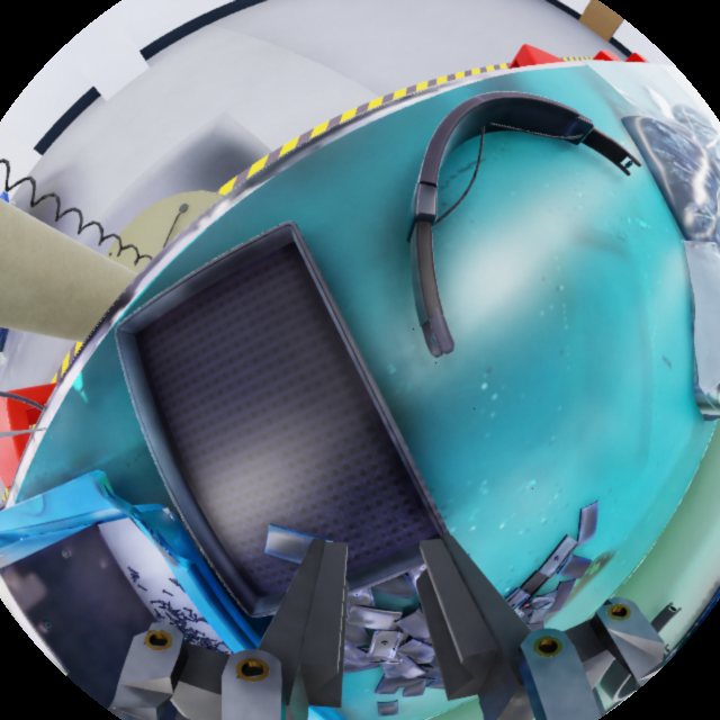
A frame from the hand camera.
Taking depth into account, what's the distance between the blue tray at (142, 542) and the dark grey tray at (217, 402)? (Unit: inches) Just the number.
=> 4.2
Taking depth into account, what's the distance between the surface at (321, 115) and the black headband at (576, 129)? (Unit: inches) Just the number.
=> 52.2
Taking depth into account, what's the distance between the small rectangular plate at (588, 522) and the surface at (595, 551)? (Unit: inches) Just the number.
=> 1.4
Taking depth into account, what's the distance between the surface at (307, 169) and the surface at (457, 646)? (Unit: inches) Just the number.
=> 7.9
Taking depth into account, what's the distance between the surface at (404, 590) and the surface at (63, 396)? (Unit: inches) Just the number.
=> 9.6
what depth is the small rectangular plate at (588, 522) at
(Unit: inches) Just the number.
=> 4.8
